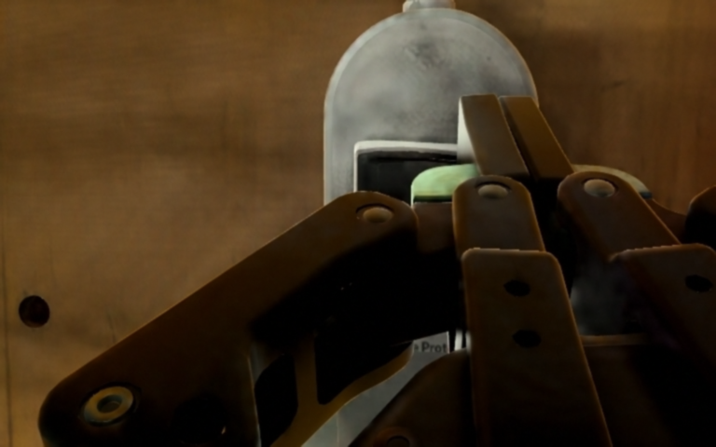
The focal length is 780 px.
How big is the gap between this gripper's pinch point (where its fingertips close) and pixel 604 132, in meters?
0.051

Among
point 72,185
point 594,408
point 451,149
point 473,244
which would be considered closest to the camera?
point 594,408

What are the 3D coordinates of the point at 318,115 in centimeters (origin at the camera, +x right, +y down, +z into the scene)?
(-1.1, -2.9, 21.0)

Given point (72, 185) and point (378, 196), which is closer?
point (378, 196)

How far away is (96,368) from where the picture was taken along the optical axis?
0.085 m

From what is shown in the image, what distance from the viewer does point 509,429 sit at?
2.85 inches

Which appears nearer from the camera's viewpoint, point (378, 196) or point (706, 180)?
point (378, 196)

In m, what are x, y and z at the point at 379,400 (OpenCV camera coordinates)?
(0.005, 0.042, 0.186)

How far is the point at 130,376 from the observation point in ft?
0.275

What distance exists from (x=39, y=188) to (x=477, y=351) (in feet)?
0.585

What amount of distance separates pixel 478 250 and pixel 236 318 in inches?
1.21

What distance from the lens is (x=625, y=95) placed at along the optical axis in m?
0.198

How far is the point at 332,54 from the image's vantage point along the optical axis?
0.208 meters

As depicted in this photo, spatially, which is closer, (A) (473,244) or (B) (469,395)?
(B) (469,395)

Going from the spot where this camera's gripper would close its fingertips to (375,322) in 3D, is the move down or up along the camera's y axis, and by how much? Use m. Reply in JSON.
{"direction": "down", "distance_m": 0.033}

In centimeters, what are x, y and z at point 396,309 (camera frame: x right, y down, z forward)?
(0.6, 1.3, 11.7)

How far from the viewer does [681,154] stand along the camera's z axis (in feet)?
0.647

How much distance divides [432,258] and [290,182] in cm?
10.5

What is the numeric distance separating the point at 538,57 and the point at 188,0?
0.095 m

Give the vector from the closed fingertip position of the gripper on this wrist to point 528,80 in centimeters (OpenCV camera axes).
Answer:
(1.0, -1.4, 1.3)

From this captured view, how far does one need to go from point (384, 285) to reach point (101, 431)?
48 mm

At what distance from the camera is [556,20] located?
0.653ft

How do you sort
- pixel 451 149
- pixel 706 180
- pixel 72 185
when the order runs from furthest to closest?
pixel 72 185, pixel 706 180, pixel 451 149

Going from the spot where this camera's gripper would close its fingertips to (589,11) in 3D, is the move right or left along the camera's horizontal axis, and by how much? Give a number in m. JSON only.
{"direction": "right", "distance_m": 0.031}

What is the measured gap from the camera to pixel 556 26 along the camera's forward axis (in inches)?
7.84

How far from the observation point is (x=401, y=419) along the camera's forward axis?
3.26 inches

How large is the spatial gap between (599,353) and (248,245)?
139mm
